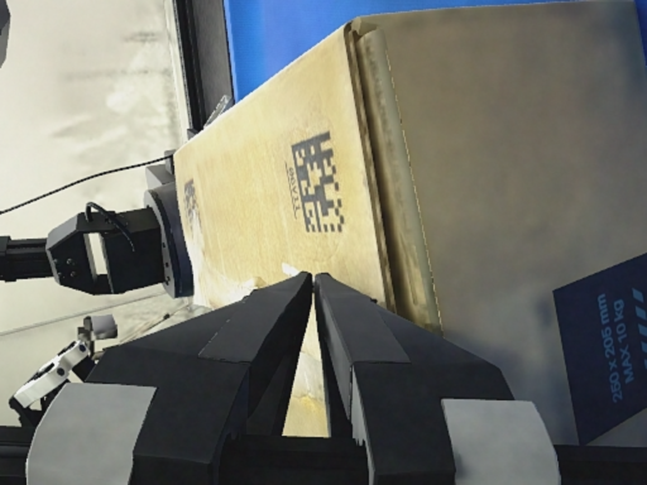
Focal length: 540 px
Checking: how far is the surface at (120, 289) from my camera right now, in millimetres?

591 millimetres

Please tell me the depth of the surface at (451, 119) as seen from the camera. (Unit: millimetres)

146 millimetres

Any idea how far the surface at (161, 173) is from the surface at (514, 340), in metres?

0.616 metres

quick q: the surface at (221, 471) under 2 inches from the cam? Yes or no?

no

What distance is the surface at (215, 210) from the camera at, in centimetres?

28.4 centimetres

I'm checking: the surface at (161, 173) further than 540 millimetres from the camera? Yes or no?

yes

